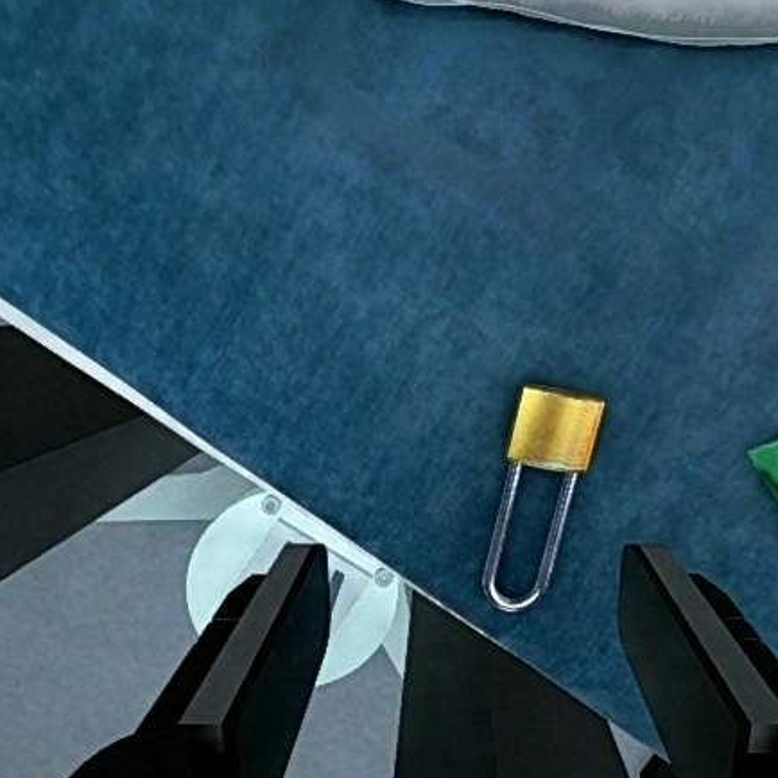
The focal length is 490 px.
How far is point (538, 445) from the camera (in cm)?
21.4
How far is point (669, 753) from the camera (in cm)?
7.2
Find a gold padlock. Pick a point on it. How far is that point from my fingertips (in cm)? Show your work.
Where the fingertips would meet: pixel (474, 596), depth ~ 9.1 cm
Gold padlock: pixel (570, 416), depth ~ 21.4 cm
Ahead = object depth - fingertip depth = 21.4 - 9.1 = 12.3 cm
Right of the fingertips ~ 4.7 cm
Down from the fingertips ~ -1.4 cm
Total distance = sqrt(ahead**2 + right**2 + down**2) = sqrt(12.3**2 + 4.7**2 + (-1.4)**2) = 13.2 cm
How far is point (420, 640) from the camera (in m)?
0.56
